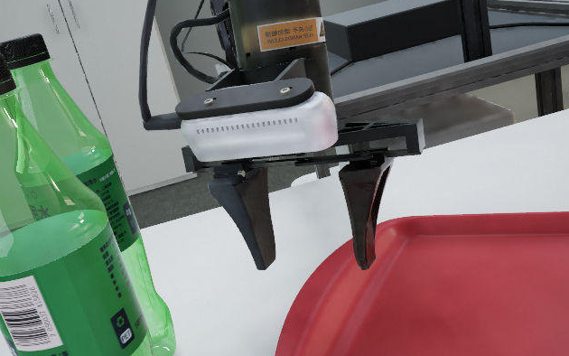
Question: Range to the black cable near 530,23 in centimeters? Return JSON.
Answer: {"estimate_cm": 108.0}

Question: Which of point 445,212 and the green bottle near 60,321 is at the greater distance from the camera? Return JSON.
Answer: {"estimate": "point 445,212"}

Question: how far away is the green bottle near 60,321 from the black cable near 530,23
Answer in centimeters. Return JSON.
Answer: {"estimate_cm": 103.0}

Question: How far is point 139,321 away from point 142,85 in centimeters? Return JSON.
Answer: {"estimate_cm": 12.7}

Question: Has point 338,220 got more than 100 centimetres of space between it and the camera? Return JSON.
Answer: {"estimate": false}

